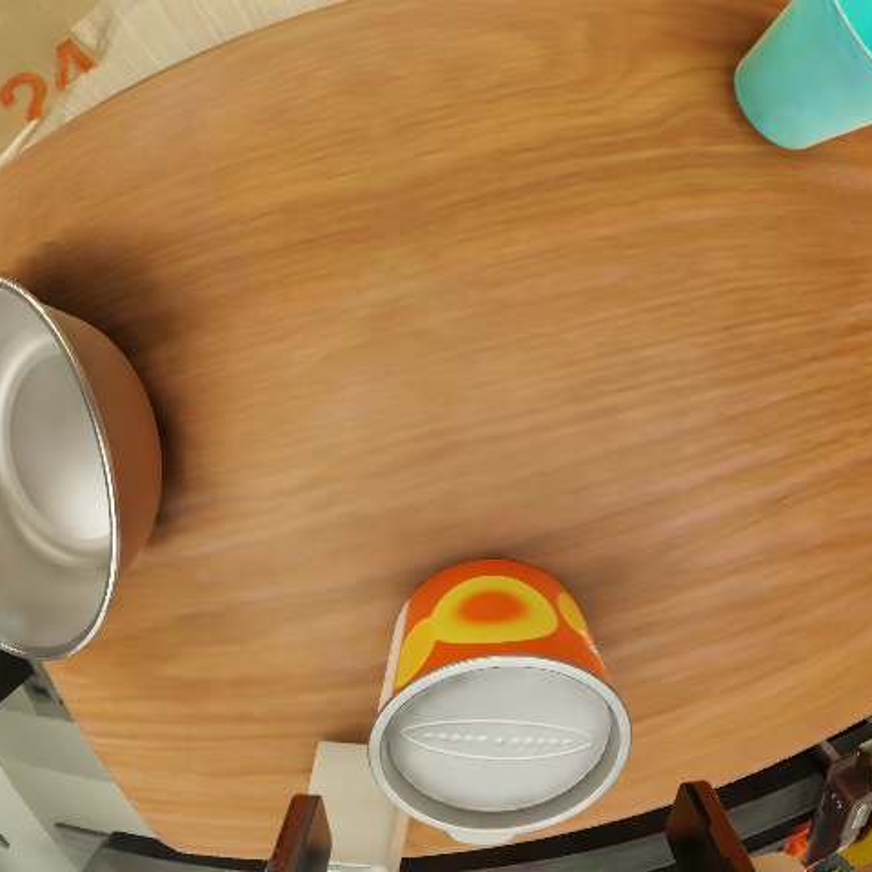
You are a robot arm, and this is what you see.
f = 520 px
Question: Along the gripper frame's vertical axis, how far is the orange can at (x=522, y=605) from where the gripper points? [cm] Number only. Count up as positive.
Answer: 4.4

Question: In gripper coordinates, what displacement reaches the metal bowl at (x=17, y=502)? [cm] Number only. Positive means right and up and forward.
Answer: -18.8, 5.8, 5.2

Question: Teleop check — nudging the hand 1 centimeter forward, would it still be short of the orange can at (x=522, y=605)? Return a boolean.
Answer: True

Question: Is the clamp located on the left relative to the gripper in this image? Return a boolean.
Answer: False

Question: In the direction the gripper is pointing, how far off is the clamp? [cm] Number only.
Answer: 2.7

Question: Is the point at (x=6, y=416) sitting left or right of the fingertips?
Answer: left

